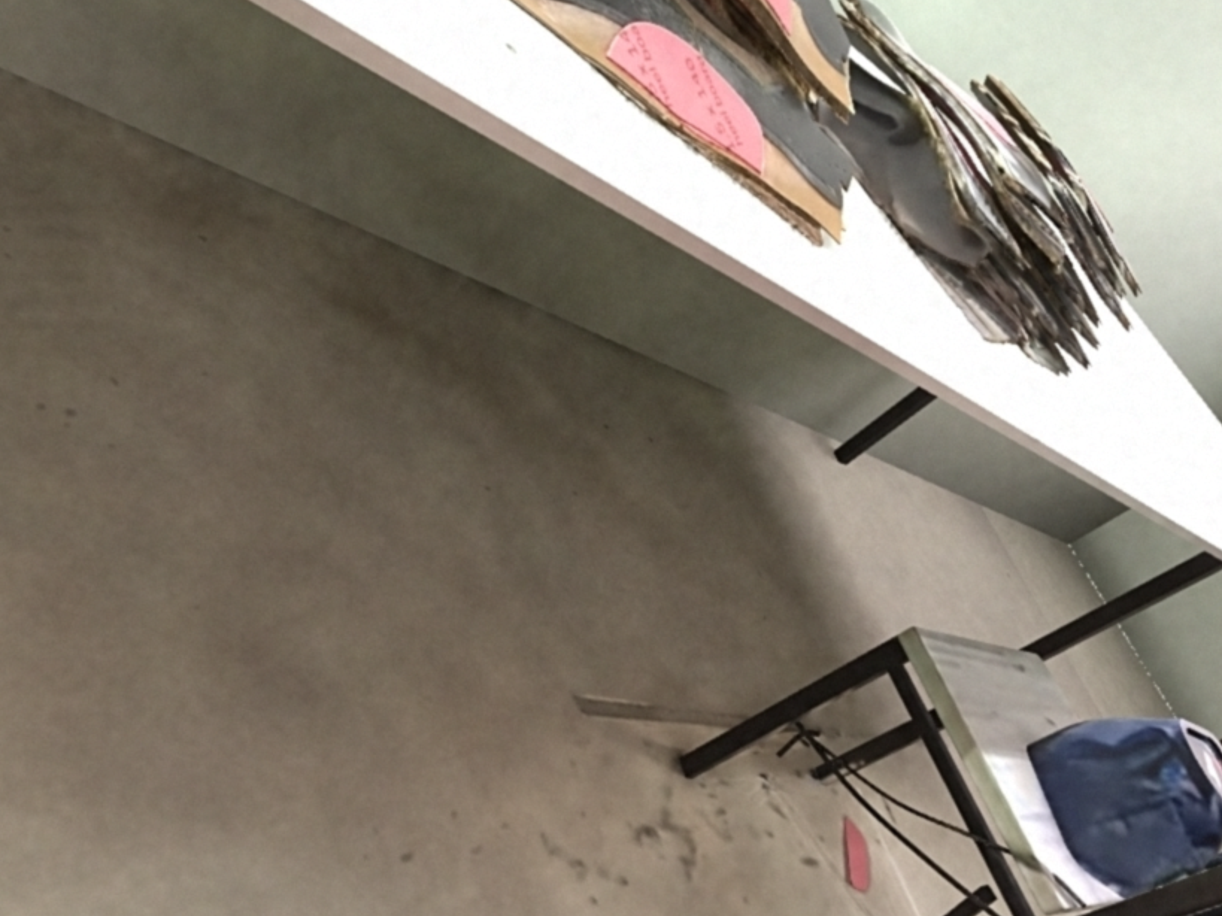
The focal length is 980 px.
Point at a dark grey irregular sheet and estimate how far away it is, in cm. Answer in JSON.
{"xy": [903, 194], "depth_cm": 94.2}
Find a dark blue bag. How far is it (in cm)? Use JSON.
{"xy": [1112, 798], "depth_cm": 115.5}
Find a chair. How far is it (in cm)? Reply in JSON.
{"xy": [988, 718], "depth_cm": 122.2}
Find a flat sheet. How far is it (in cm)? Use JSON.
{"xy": [687, 75], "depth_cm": 65.1}
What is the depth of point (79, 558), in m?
1.03
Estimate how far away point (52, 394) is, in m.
1.12
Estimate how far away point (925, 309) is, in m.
0.84
